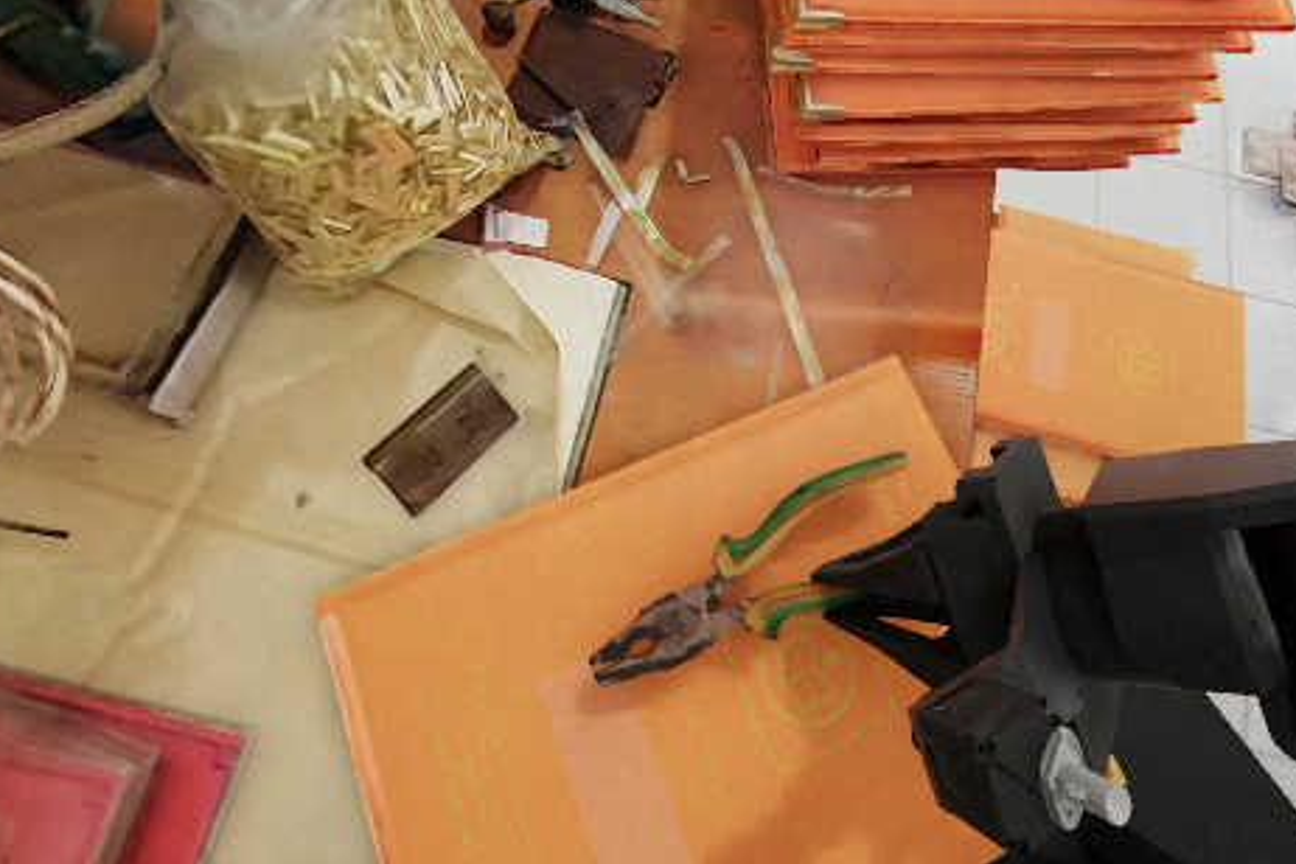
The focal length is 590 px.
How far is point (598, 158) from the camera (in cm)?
37.8
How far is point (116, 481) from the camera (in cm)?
32.1
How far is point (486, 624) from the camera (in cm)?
29.3
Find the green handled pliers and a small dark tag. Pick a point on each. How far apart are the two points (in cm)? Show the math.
Green handled pliers: pixel (674, 621), depth ≈ 26.2 cm
Small dark tag: pixel (447, 447), depth ≈ 32.9 cm
Difference across the image ≈ 14.6 cm
Depth difference = 32.9 - 26.2 = 6.7 cm
Straight-line distance = √(difference across the image² + depth difference²) = √(14.6² + 6.7²) = 16.1 cm
